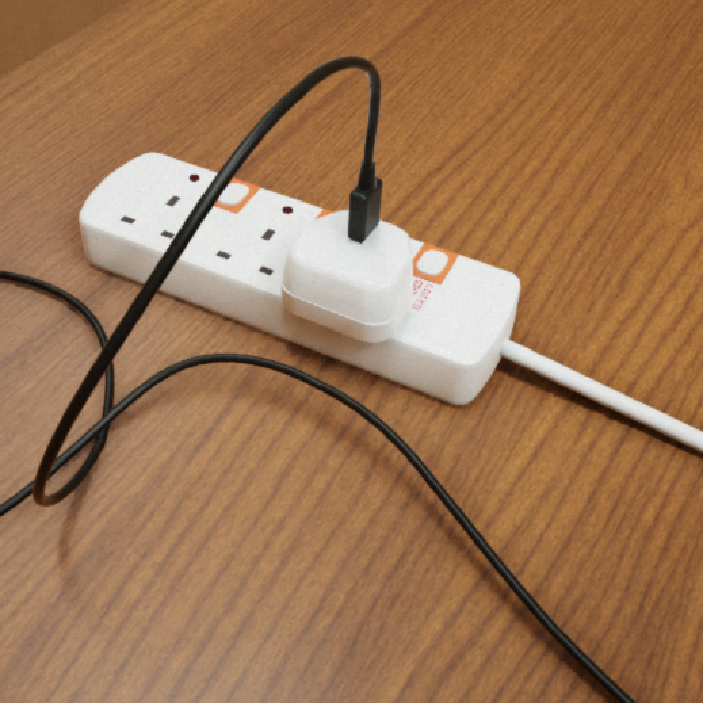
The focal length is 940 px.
depth to the spot at pixel [504, 121] = 22.0in
Euclidean the spot at pixel [80, 621]–the black charging cable plug at pixel [365, 224] = 7.3in
3D dist the white charger plug at pixel [379, 268] to the spot at pixel [233, 328] = 3.5in
farther object (the spot at pixel [318, 197] | the white charger plug at pixel [379, 268]) = the spot at pixel [318, 197]
true distance the spot at pixel [179, 591] to the spot at pixel [318, 197] = 9.4in
